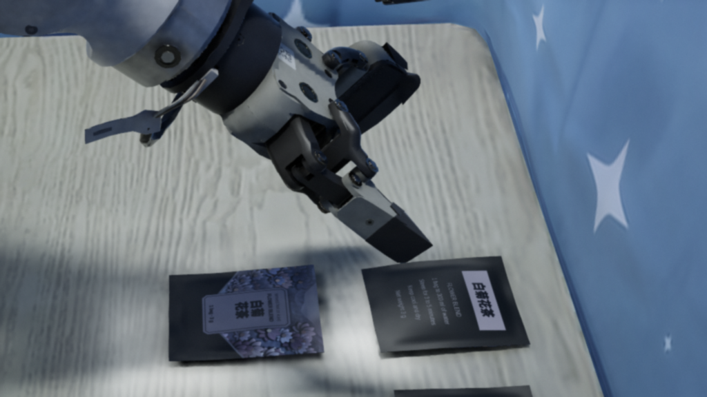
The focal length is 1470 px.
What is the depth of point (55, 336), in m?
0.861
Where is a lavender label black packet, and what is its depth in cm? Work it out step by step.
Position in the image: (491, 318)
Edges: (370, 308), (514, 300)
Size in the image = sqrt((514 - 370)^2 + (308 - 300)^2) = 144 px
True size: about 8.9 cm
Depth = focal length * true size / size in the image = 1470 * 8.9 / 144 = 90.9 cm
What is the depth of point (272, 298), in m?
0.881
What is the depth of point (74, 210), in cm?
95.3
